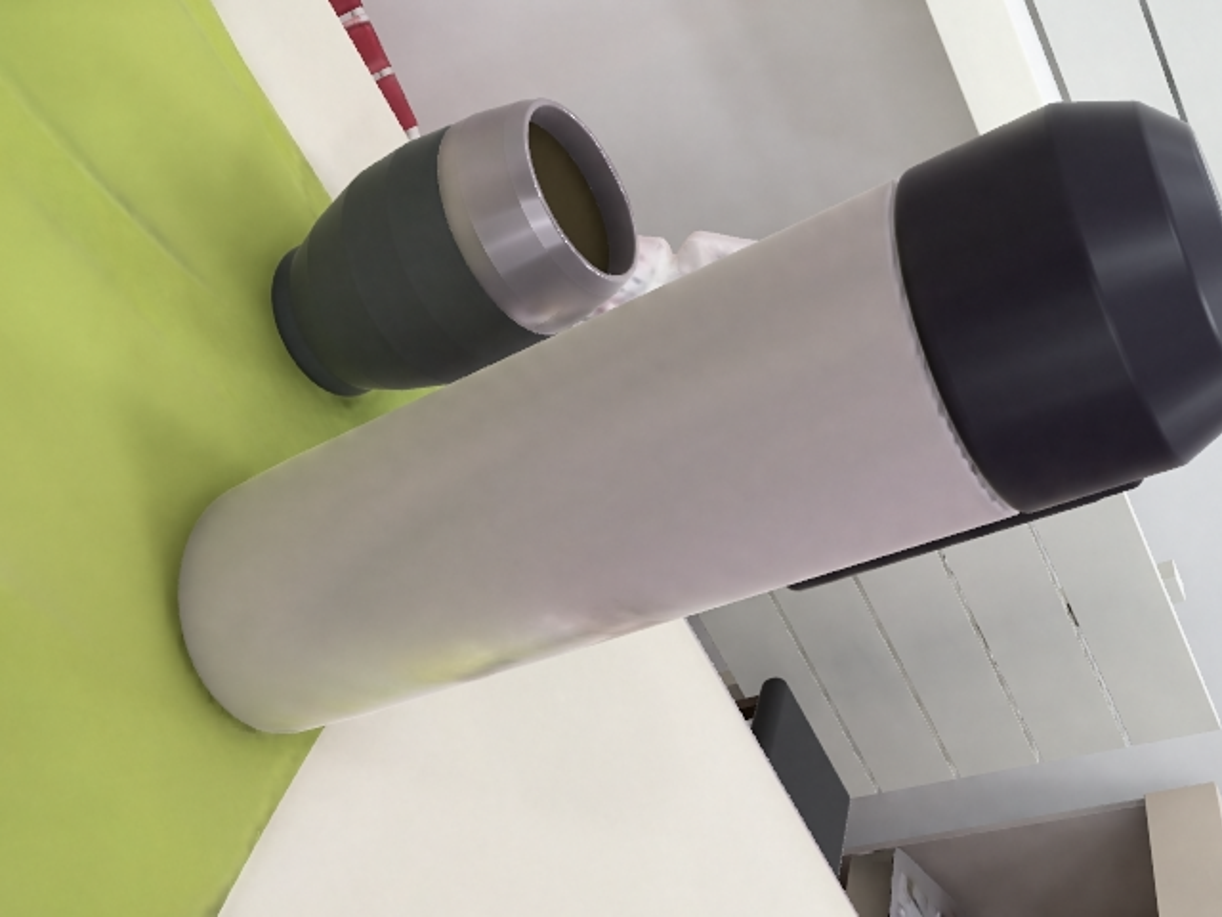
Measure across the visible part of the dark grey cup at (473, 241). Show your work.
Physical size ≈ 12.8 cm
Edge pixels: (279, 332), (618, 174)
Apparent size = √((618 - 279)² + (332 - 174)²) = 374 px
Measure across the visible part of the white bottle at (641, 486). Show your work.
Physical size ≈ 7.6 cm
Edge pixels: (590, 319), (681, 618)
Apparent size = √((681 - 590)² + (618 - 319)²) = 313 px
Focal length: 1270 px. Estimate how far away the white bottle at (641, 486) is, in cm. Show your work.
Distance from the camera = focal length · physical size / apparent size = 1270 · 7.6 / 313 = 30.8 cm
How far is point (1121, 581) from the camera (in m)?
1.622
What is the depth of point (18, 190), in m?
0.359
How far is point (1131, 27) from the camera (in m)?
1.603
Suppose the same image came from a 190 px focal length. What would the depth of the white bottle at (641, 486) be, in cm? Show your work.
Distance from the camera = focal length · physical size / apparent size = 190 · 7.6 / 313 = 4.6 cm
